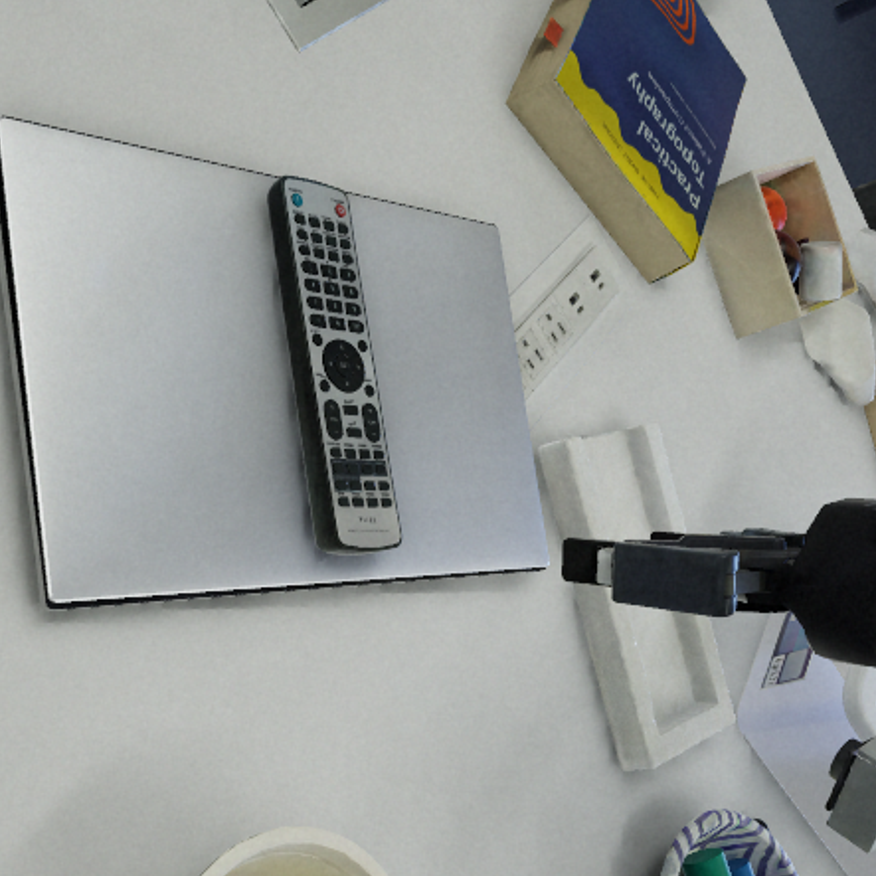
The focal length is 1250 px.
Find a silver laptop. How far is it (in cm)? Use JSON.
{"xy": [178, 499], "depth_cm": 60.1}
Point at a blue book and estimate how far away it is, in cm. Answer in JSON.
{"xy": [641, 56], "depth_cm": 95.4}
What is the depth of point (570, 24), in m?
0.909
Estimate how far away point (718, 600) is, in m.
0.525
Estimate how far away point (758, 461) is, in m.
1.045
